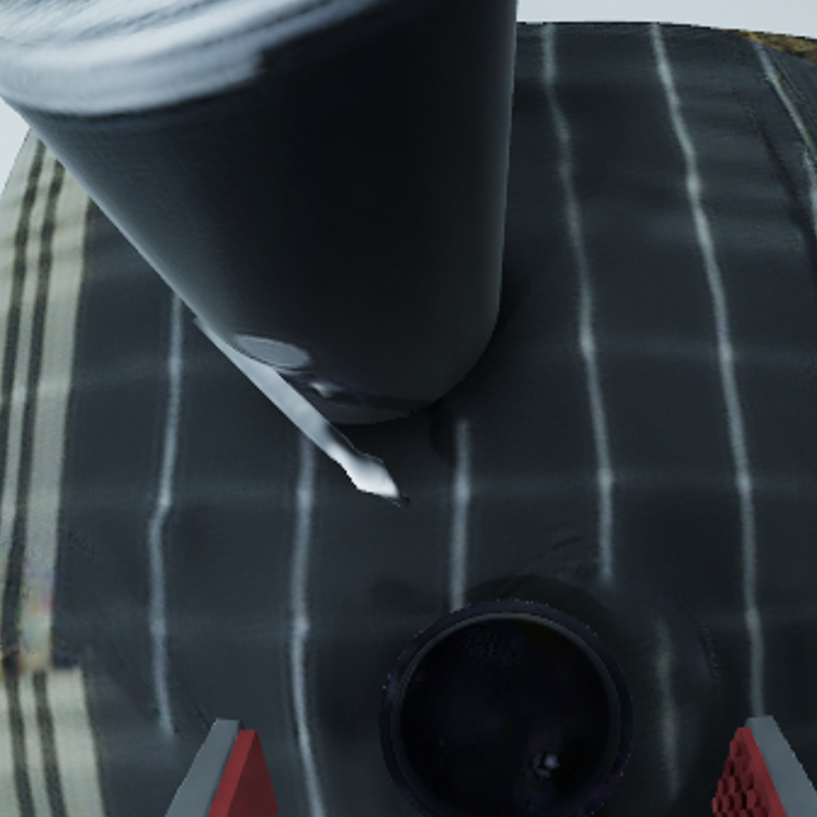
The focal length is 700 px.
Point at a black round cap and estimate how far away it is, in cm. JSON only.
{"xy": [498, 745], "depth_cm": 16.8}
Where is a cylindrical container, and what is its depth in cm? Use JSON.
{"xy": [313, 18], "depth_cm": 5.5}
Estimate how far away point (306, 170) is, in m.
0.076
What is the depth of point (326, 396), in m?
0.159
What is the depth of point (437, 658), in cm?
17.2
